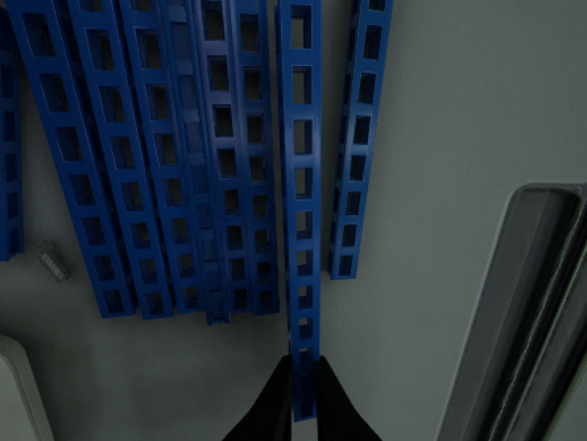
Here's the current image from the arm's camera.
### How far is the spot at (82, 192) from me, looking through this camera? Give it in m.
Estimated at 0.081m.

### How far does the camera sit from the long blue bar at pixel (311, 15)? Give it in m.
Its depth is about 0.063m.

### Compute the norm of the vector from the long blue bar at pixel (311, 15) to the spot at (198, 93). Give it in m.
Around 0.033m.

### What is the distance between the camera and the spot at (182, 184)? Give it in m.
The camera is 0.081m from the spot at (182, 184).

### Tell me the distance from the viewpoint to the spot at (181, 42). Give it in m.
I'd estimate 0.071m.

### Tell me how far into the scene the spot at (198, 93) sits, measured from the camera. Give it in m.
The spot at (198, 93) sits about 0.073m away.

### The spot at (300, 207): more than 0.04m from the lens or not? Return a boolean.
true

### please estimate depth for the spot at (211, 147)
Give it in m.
It's roughly 0.079m from the lens.

